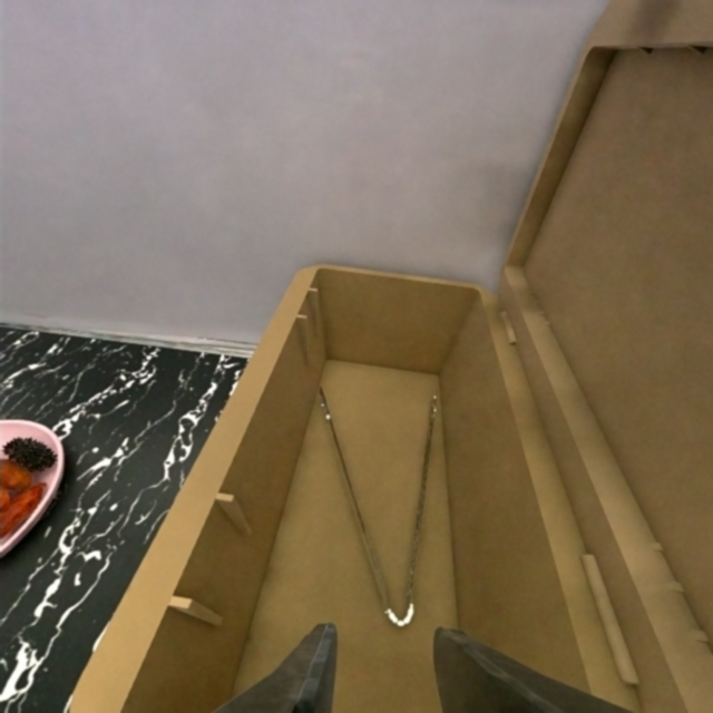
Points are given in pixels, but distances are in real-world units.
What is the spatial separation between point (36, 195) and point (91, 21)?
23.7 centimetres

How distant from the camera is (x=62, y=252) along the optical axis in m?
0.476

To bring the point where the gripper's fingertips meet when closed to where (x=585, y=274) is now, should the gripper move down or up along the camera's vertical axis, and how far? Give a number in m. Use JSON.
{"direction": "up", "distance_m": 0.141}

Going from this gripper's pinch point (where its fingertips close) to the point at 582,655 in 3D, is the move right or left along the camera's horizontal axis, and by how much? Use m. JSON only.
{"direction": "right", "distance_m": 0.111}

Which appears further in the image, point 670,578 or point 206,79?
point 206,79

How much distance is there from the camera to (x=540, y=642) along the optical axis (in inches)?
7.70

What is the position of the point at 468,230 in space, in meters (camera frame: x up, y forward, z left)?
(0.161, 0.400, -0.142)

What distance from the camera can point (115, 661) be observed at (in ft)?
0.501

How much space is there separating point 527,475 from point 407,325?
11.04 inches

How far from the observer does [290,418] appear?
36.1 cm

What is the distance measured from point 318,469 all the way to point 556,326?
1.031 feet

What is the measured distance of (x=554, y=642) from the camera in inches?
7.30

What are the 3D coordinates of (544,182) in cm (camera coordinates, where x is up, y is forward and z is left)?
(18.3, 33.1, -19.7)

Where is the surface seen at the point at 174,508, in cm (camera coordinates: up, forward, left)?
(-9.8, 20.3, 11.8)

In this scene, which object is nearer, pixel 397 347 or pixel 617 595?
pixel 617 595

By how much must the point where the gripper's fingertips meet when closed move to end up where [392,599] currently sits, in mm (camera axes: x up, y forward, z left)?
(-171, 229, -28)

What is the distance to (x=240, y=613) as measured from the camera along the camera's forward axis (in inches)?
10.40

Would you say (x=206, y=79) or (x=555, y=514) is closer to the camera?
(x=555, y=514)

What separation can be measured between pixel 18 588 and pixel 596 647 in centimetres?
47.6

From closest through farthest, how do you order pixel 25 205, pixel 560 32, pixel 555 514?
pixel 555 514
pixel 560 32
pixel 25 205

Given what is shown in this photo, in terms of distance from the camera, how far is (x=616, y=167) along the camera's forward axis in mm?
245

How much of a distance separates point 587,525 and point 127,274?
2.088 feet

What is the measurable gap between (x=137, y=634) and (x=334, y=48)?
0.458 metres

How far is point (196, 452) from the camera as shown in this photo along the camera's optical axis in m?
0.412

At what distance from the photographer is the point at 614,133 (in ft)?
0.825

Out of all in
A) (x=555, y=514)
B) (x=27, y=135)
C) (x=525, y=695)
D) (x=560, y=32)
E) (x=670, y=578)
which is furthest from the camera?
(x=27, y=135)

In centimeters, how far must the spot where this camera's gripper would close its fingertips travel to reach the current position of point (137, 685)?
15.7
